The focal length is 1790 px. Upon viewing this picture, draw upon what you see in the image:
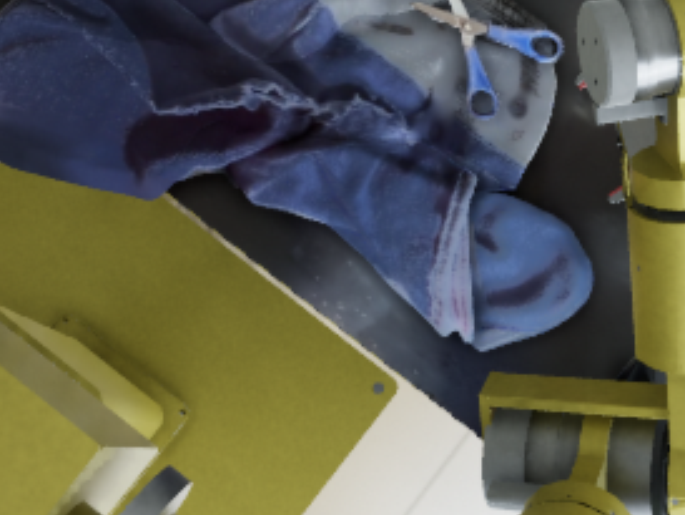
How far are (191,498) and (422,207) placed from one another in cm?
59.7

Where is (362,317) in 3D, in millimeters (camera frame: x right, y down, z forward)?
(17, 50, 1495)

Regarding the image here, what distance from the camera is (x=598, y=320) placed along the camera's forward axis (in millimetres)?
1496

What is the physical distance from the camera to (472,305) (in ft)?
4.85

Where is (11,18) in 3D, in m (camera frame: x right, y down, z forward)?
(-0.276, -0.199, 1.496)

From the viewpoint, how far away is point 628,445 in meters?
1.15

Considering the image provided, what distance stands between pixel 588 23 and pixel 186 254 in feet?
3.29

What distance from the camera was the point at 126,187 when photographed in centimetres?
149.2

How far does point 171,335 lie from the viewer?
6.433 feet

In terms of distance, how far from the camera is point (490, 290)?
147.4 centimetres

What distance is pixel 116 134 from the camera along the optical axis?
4.876 feet

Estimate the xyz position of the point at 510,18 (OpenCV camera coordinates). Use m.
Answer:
(0.143, -0.202, 1.510)

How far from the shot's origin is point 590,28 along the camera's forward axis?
1025 millimetres

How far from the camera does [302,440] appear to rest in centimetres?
194.9

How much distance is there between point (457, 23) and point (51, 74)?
1.121 ft
